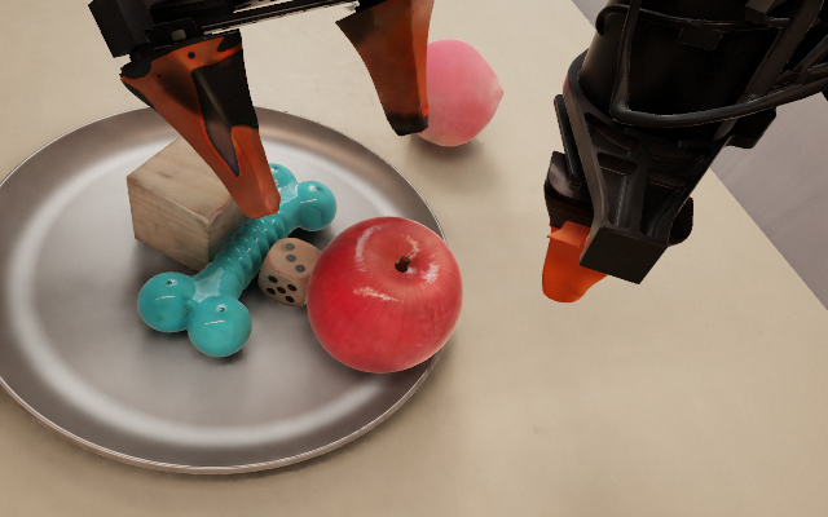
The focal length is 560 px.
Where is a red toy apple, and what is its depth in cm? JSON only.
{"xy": [361, 301], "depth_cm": 25.5}
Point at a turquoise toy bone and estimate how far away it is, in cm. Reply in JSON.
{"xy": [315, 204], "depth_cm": 33.8}
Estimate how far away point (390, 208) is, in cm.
39.2
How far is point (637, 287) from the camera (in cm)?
41.7
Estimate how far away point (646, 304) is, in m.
0.409
